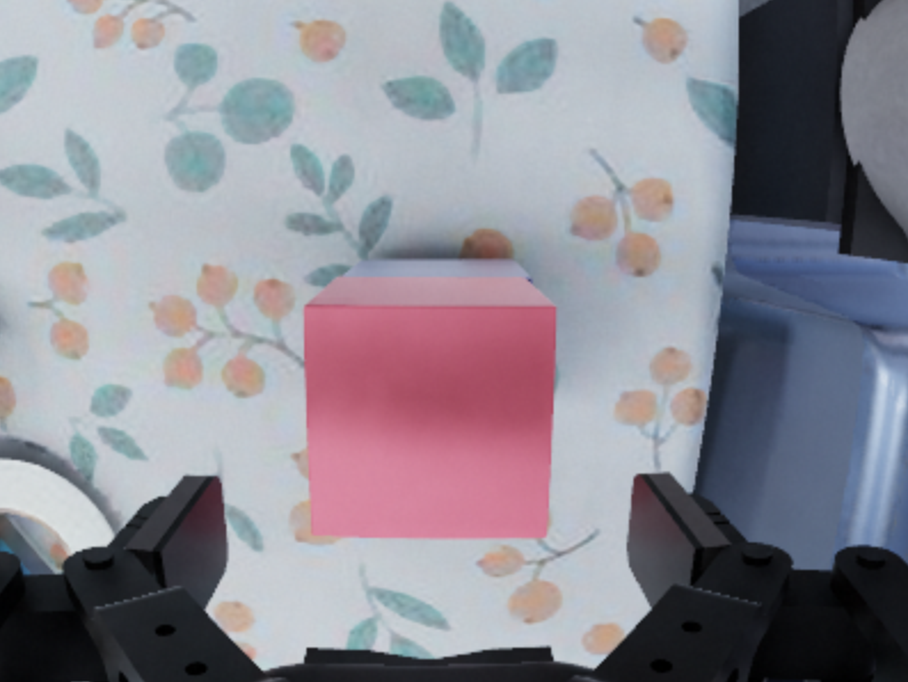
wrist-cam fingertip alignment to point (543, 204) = 54 mm right; 62 mm up
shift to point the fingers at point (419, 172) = 3 mm left; 76 mm up
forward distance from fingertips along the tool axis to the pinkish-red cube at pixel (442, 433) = 52 mm
